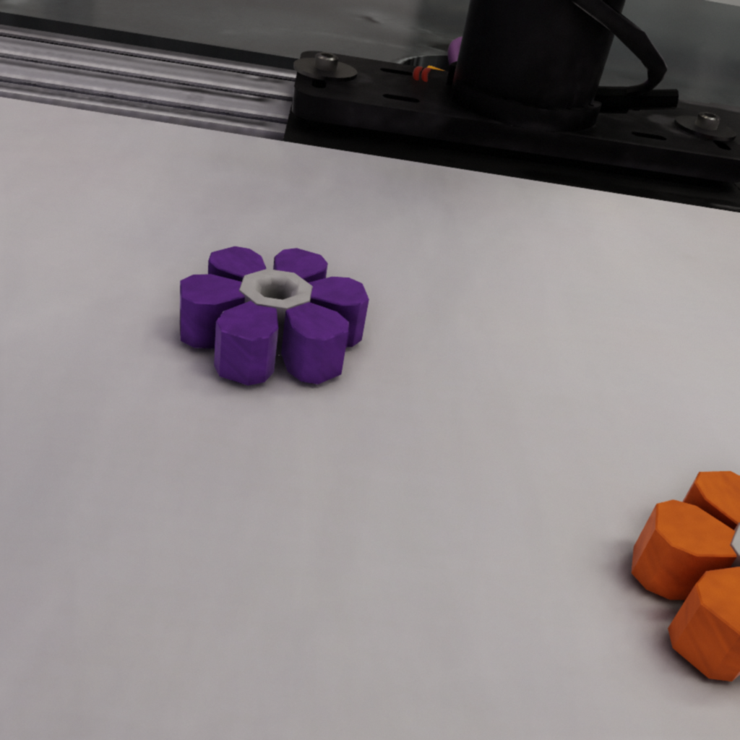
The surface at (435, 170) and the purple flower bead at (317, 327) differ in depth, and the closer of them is the purple flower bead at (317, 327).
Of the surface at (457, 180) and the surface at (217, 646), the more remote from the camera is the surface at (457, 180).
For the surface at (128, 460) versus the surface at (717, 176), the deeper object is the surface at (717, 176).
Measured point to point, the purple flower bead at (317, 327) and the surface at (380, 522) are 4.9 cm apart.
